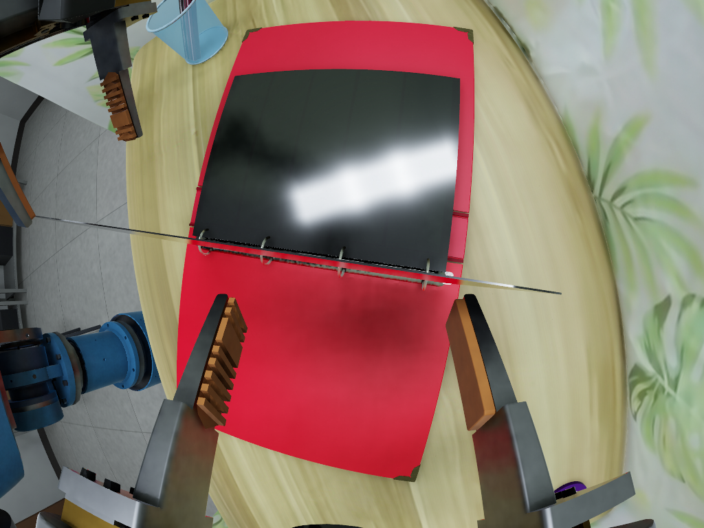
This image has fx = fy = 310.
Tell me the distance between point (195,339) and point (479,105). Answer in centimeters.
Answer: I get 43.8 centimeters.
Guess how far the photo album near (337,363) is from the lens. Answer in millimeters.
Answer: I'd estimate 308 millimeters.
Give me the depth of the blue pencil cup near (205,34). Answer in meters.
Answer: Somewhere near 0.315 meters.
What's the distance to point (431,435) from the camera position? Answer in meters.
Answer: Somewhere near 0.292 meters.
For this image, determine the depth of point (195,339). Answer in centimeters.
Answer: It's about 33.8 centimeters away.
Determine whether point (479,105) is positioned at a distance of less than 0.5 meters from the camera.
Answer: yes
